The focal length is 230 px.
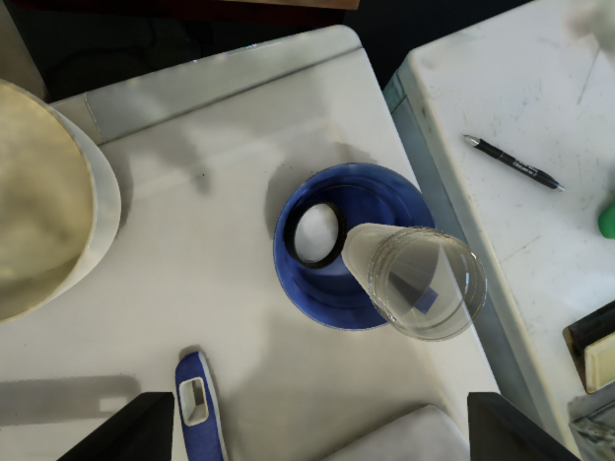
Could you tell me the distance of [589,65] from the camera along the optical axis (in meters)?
0.258

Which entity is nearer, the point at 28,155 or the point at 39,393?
the point at 28,155

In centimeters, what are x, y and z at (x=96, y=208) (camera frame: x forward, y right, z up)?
(14.0, -11.8, 1.4)

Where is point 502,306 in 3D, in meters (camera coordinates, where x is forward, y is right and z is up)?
(0.296, 0.265, -0.101)

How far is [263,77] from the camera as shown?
182 millimetres

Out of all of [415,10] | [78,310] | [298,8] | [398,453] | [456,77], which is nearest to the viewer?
[398,453]

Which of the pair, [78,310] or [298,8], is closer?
[78,310]

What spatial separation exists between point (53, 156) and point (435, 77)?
0.373 m

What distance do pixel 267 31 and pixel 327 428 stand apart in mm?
1543

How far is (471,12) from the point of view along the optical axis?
1.127 metres

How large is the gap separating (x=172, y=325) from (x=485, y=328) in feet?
1.441

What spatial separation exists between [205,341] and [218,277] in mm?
53

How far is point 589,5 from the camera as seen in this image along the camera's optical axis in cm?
25.0

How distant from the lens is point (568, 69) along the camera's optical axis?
0.258 meters

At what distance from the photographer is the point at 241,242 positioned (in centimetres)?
19.5

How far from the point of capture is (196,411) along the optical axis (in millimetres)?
189

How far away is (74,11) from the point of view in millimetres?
421
